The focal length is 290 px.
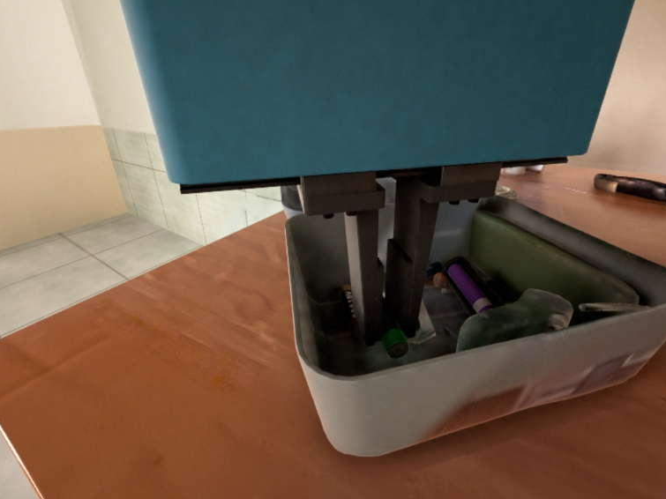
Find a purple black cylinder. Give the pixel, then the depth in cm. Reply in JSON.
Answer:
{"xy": [475, 301], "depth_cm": 17.6}

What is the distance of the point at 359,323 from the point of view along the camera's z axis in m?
0.142

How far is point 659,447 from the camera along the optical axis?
0.125m

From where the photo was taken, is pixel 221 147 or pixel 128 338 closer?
pixel 221 147

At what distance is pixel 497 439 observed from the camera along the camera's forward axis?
0.435ft

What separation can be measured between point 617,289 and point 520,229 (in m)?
0.065

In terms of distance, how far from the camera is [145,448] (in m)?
0.140

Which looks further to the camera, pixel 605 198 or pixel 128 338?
pixel 605 198

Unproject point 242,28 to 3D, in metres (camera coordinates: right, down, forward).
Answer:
(-0.020, -0.050, 0.060)

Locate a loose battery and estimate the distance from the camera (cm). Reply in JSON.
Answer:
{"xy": [392, 339], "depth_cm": 12.5}

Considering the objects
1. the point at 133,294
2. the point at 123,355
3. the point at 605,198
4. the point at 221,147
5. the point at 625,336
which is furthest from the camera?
the point at 605,198

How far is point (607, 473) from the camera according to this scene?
4.69 inches

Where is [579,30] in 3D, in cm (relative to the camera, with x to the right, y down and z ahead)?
(7.2, -6.4, 7.2)

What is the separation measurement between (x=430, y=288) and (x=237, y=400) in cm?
14.0

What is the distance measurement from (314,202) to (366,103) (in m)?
0.032

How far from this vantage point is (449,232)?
23.0 cm

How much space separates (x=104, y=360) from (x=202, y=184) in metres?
0.155

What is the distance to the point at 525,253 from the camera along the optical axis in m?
0.183

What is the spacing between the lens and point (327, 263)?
22.2cm
